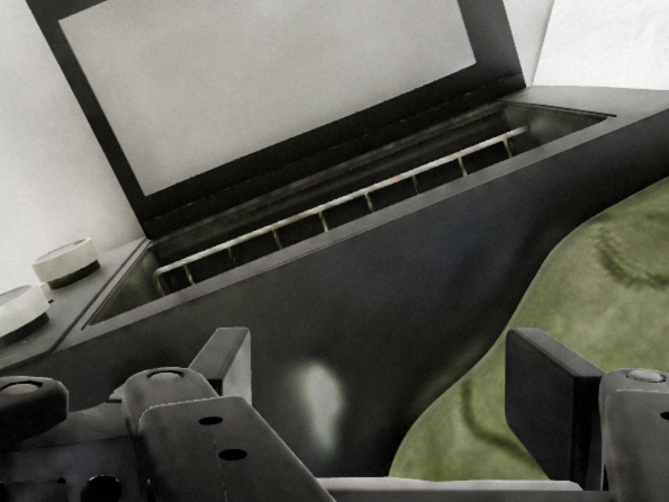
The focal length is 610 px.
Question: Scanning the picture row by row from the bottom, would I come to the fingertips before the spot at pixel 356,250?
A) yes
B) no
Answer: A)

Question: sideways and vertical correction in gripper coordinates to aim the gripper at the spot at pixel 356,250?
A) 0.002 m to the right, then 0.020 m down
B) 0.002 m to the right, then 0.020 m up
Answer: B)

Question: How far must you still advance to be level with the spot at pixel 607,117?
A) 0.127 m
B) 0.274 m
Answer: A)

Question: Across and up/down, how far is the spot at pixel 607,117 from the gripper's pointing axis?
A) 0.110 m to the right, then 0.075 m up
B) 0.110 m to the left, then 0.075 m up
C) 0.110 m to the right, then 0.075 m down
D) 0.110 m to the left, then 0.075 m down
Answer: A)

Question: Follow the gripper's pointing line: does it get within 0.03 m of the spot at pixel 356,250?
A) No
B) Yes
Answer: B)

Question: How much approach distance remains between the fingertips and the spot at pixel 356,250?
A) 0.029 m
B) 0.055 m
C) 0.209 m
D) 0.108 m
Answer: D)

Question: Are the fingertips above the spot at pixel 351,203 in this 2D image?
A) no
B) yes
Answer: A)

